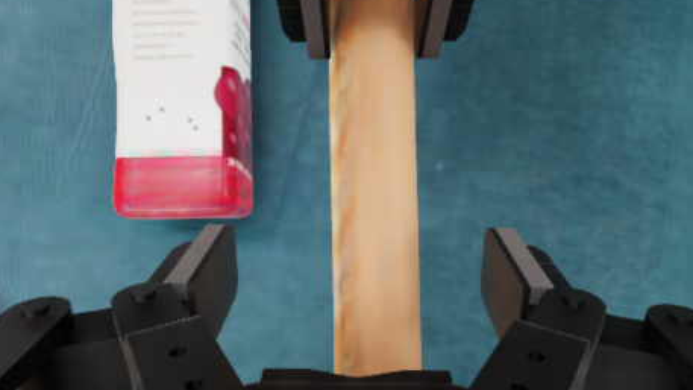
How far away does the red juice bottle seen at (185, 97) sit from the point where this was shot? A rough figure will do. 26cm
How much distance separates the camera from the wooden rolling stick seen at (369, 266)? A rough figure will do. 15cm
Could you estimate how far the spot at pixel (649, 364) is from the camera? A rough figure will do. 10cm
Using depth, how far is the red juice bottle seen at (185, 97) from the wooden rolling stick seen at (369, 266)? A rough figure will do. 15cm
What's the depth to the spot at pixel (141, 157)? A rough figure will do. 26cm
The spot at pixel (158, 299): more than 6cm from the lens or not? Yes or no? yes
